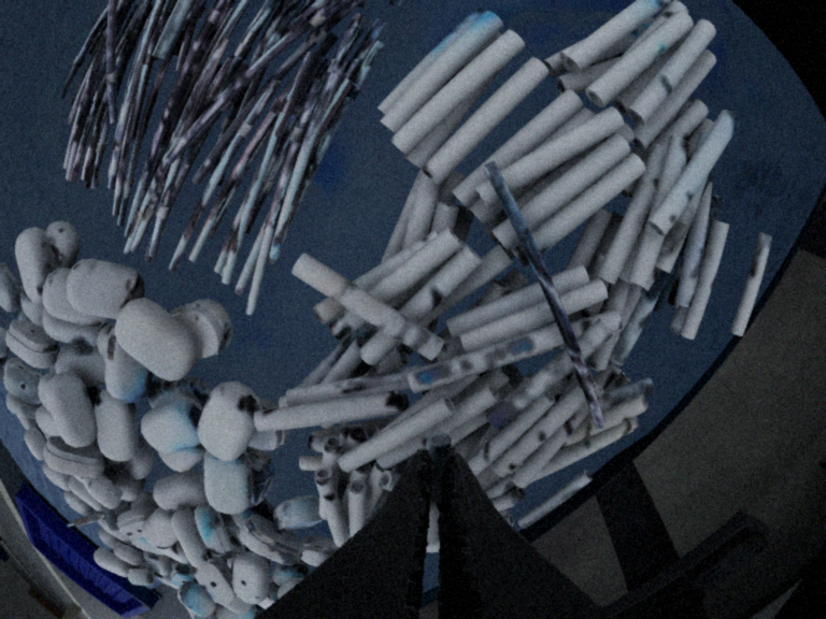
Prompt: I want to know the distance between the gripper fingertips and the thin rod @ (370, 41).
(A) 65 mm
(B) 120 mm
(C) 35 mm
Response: (B) 120 mm

